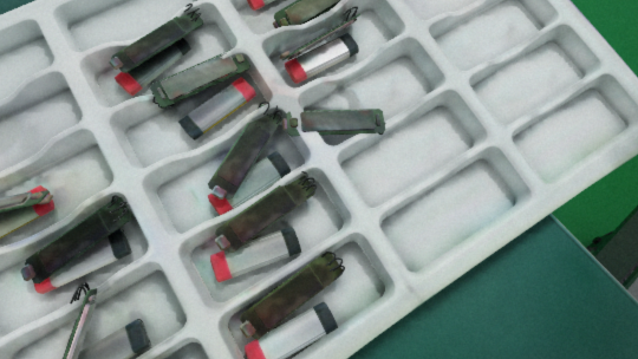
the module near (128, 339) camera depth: 23.2 centimeters
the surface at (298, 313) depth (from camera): 25.0 centimeters
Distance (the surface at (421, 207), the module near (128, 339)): 19.8 centimeters
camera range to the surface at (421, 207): 27.3 centimeters
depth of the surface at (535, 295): 26.2 centimeters
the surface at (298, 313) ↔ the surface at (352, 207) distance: 7.4 centimeters
